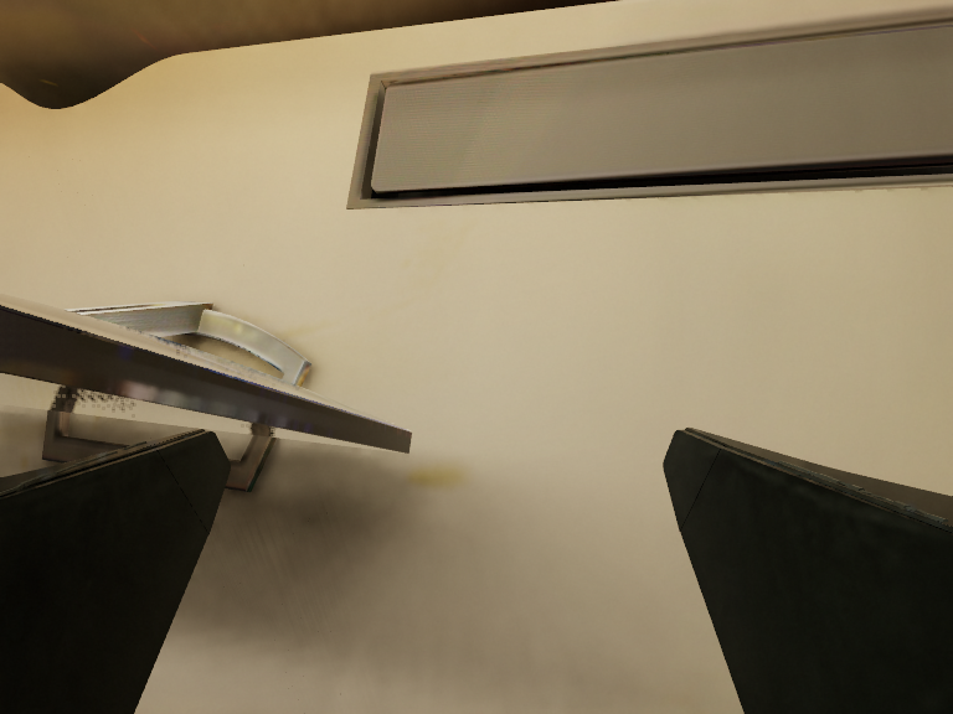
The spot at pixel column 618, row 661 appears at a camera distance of 0.338 m.
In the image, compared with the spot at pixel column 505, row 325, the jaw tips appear lower.
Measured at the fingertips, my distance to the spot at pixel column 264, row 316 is 0.397 m.
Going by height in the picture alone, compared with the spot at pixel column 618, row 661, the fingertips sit higher.
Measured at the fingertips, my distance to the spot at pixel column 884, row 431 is 0.339 m.
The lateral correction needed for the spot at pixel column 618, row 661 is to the right.
